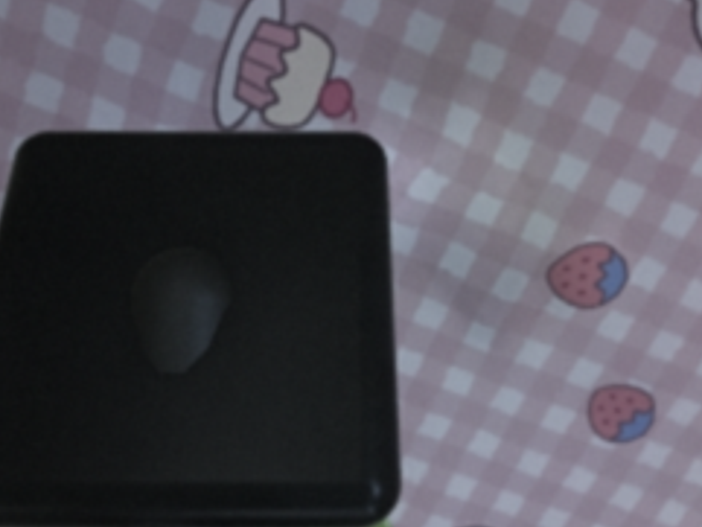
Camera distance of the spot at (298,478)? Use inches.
The camera is 2.1 inches from the spot at (298,478).
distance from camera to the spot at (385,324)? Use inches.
Depth: 2.4 inches.
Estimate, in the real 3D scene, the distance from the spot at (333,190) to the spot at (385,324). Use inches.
Roughly 0.6 inches in a straight line.
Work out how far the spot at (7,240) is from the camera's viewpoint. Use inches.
I'd say 2.4 inches.
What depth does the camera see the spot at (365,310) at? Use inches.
2.3 inches.
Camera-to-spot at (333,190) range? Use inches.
About 2.6 inches from the camera.
